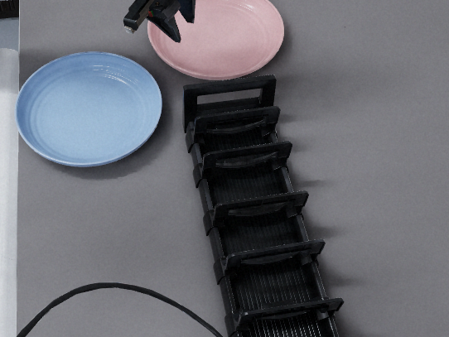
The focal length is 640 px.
- In this picture, how far from the camera is the black dish rack? Tell me briefly.
- Roughly 0.828 m.
- Planning a pinch grasp on the blue plate @ column 105, row 92: how wide is it? Tell me briefly.
- Around 0.199 m, I'd say.
- Straight-line distance, the black dish rack @ column 229, row 132 to the blue plate @ column 105, row 92? Tell me briefly.
- It's about 0.190 m.
- Range to the blue plate @ column 105, row 92? Tell me briefly.
- Depth: 0.900 m.
